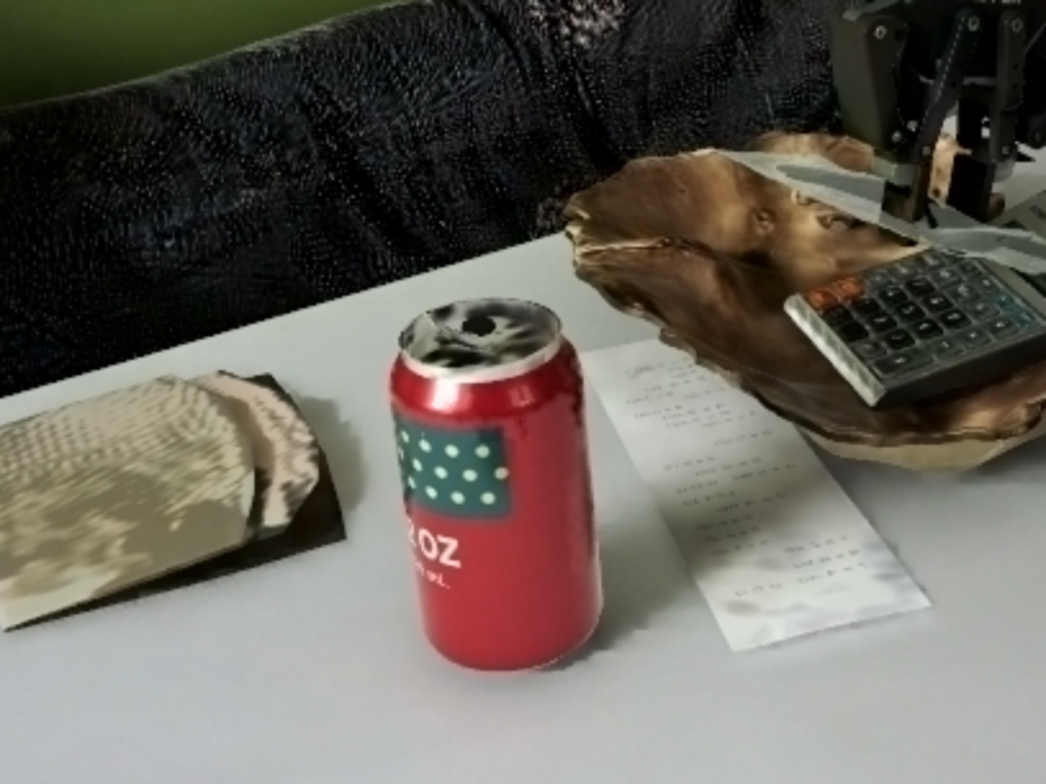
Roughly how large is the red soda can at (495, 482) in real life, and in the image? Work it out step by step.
Physical size: about 13.2 cm
Opposite edges: (477, 298), (514, 673)
Size in the image = sqrt((514 - 477)^2 + (673 - 298)^2) = 377 px
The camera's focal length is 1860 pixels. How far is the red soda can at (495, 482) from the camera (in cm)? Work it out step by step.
Depth = focal length * physical size / size in the image = 1860 * 13.2 / 377 = 65.1 cm
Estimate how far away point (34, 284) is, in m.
1.247
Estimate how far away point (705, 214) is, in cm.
93.4
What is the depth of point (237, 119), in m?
1.324
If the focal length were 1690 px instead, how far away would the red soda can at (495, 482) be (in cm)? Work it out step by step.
Depth = focal length * physical size / size in the image = 1690 * 13.2 / 377 = 59.2 cm
